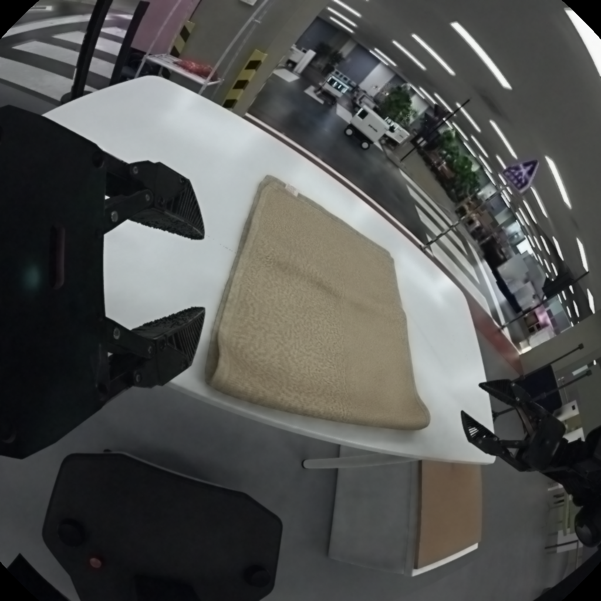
Operator: Work out how far left or right the beige towel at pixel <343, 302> is from the claw.
A: 12 cm to the left
B: 12 cm to the right
Robot: B
Operator: Left of the end effector or right of it, where's pixel <261, 420>?
A: left
B: right
Robot: B
Operator: You're looking through the wrist camera. How would you move to aim straight at pixel <285, 191>?
A: 3 cm to the right / 15 cm down
B: 3 cm to the right / 15 cm up
C: 3 cm to the left / 15 cm down
D: 3 cm to the left / 15 cm up
Robot: B
